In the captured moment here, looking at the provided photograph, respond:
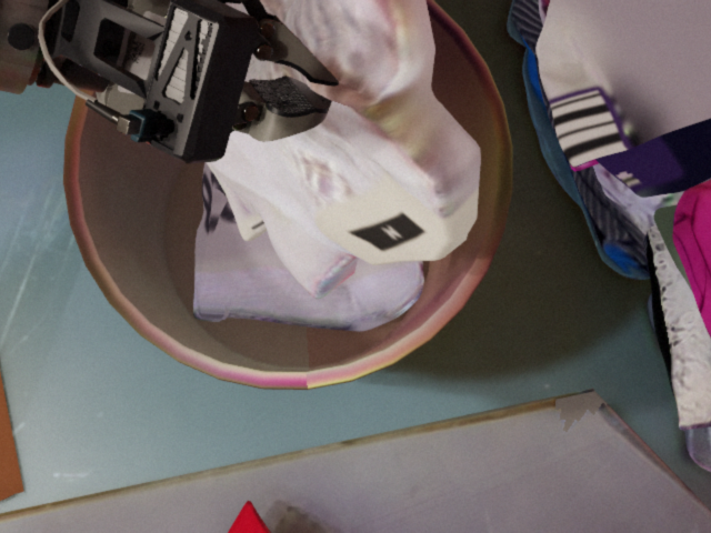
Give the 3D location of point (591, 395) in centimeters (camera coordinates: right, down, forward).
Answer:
(19.7, 10.8, 118.5)

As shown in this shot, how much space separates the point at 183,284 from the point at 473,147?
500mm

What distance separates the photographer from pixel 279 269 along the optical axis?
1168mm

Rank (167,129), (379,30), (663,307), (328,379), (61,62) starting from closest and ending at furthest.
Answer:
(167,129) < (61,62) < (379,30) < (328,379) < (663,307)

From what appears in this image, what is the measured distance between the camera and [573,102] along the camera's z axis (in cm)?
112.4

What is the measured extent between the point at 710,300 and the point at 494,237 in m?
0.22

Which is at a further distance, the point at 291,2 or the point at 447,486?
the point at 447,486

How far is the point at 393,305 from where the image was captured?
1204 mm

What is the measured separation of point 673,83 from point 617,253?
159mm

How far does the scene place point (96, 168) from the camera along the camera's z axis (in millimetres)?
1001

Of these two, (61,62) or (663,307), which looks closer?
(61,62)

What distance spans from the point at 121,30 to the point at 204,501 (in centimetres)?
56.3

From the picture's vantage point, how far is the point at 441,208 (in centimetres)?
78.6

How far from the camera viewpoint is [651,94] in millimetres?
1124

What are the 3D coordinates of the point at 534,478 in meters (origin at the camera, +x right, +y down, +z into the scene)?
(0.148, 0.175, 1.172)

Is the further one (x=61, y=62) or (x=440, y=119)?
(x=440, y=119)

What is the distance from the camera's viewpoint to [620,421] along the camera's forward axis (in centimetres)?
118.0

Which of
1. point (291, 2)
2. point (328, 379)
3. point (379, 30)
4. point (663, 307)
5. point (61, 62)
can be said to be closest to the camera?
point (61, 62)

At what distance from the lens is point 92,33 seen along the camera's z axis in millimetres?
647

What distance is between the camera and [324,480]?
45.95 inches

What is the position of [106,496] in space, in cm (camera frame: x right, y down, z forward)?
(-20.3, 18.7, 116.0)

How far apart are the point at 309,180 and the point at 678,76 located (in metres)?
0.40

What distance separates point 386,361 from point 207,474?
286mm
